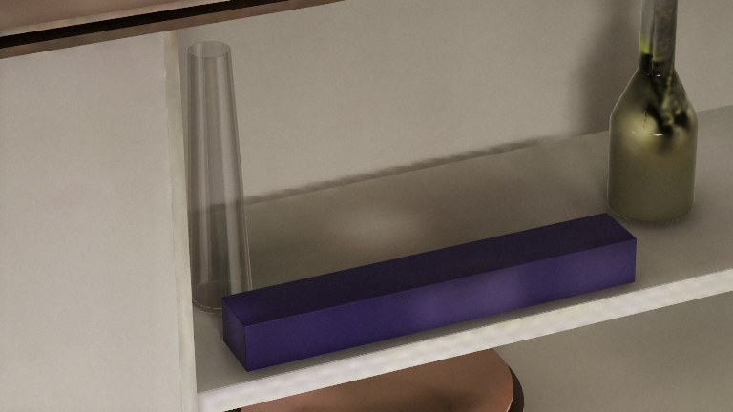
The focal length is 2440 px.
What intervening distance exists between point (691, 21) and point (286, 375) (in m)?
0.501

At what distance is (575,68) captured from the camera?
1874mm

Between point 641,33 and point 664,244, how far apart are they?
15.1 centimetres

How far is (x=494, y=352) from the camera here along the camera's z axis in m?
1.807

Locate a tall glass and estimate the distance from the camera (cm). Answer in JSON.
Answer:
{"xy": [226, 206], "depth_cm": 162.7}

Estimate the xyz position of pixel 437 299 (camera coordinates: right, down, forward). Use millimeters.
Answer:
(47, 63, 1630)

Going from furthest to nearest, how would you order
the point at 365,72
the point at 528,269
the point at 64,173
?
the point at 365,72
the point at 528,269
the point at 64,173

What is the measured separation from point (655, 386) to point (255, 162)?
34.3 cm

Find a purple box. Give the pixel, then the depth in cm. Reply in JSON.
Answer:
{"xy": [270, 339], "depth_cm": 158.9}

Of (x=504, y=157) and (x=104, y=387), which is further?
(x=504, y=157)

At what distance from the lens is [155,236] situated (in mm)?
1463

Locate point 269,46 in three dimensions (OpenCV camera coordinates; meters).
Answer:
(-0.070, -0.115, 1.757)

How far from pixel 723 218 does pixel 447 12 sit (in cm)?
25.3

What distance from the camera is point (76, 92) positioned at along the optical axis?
1.400 meters

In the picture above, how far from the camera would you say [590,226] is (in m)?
1.693

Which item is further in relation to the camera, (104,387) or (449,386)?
(449,386)

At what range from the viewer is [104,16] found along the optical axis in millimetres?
1299

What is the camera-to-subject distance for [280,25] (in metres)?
1.753

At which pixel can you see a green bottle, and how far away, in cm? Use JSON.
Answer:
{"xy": [663, 112], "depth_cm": 173.5}

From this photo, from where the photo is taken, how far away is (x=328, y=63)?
70.21 inches
